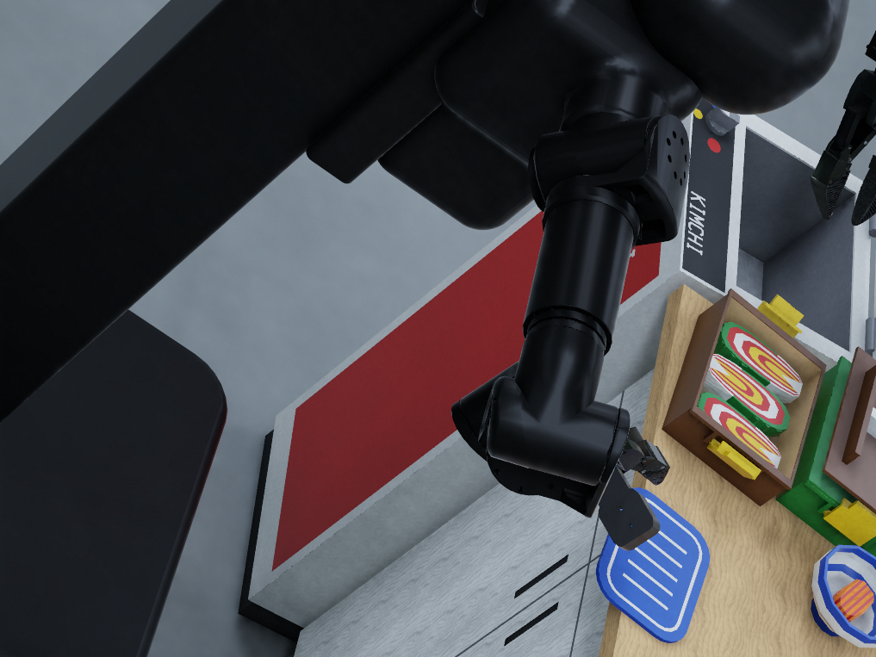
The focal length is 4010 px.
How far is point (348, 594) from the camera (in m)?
5.125
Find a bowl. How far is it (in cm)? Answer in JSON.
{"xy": [825, 585], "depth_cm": 439.0}
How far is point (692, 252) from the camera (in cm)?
461.9
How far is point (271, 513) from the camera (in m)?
5.211
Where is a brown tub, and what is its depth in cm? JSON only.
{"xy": [750, 479], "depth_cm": 445.3}
